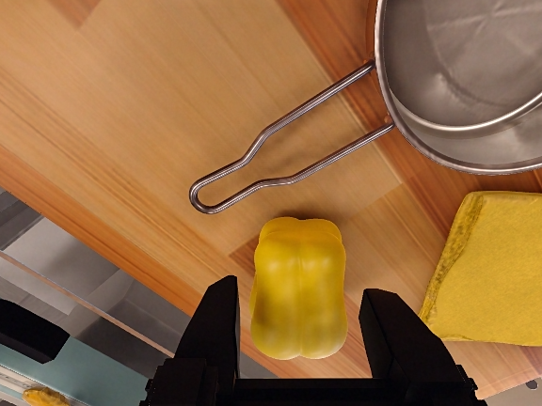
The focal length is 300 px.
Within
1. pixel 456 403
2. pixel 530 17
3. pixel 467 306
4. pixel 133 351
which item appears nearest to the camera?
pixel 456 403

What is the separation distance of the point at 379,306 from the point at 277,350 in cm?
4.6

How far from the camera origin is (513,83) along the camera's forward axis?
11.7cm

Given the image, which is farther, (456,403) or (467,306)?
(467,306)

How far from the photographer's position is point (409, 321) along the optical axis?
4.08 inches

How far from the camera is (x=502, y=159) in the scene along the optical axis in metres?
0.107

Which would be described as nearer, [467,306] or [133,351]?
[467,306]

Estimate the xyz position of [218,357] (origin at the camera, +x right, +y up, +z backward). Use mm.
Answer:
(-16, -49, -96)

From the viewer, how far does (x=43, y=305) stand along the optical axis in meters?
0.902

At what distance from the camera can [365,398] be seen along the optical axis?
3.59 inches

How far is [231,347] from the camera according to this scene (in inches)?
3.87

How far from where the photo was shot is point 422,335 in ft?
0.320

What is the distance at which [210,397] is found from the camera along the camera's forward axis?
0.281 ft

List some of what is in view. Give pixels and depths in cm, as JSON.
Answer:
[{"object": "saucepan", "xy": [506, 94], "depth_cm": 11.9}, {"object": "yellow bell pepper", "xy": [313, 284], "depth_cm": 11.8}]

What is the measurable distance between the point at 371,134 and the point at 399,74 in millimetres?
36

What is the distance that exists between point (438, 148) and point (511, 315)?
0.132 meters

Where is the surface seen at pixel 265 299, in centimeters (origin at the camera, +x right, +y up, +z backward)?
(-0.2, -4.0, -12.4)
